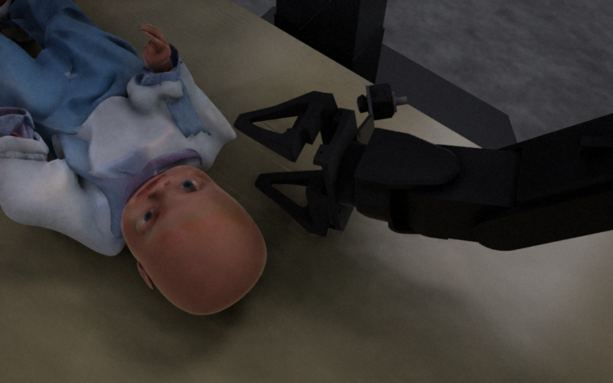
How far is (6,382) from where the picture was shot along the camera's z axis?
636 mm

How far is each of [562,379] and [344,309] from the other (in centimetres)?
20.5

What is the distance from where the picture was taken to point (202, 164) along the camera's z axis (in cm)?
68.4

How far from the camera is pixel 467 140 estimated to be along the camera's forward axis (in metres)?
0.782

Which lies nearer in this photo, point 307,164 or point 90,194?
point 90,194

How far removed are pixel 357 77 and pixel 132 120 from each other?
269mm

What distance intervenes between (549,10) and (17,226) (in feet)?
5.253

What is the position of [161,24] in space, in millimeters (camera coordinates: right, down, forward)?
(-170, -196, 853)

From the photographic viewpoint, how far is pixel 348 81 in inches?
32.21

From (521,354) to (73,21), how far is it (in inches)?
21.69

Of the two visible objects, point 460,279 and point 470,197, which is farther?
point 460,279

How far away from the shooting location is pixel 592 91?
178.1 centimetres

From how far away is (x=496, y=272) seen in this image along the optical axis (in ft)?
2.308

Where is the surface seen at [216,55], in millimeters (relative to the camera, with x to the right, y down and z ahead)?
(-103, -155, 831)

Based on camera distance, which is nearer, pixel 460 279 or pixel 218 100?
pixel 460 279

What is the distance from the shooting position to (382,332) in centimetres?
66.9

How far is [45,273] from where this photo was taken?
68.9cm
